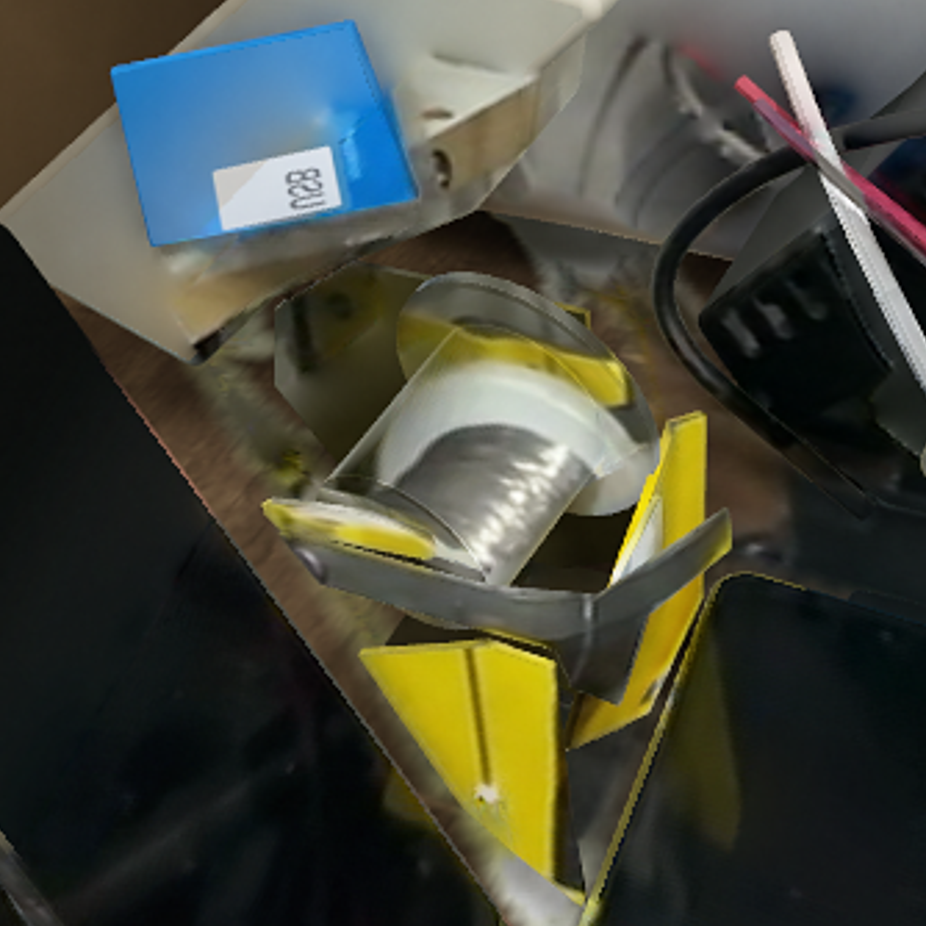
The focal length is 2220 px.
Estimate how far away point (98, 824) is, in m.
0.305
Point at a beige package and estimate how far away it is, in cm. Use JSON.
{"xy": [317, 81], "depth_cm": 45.6}
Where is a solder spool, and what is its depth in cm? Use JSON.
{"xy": [453, 514], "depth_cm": 38.8}
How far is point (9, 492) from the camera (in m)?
0.306
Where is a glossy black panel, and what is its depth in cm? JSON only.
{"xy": [106, 652], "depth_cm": 31.2}
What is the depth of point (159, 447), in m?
0.327
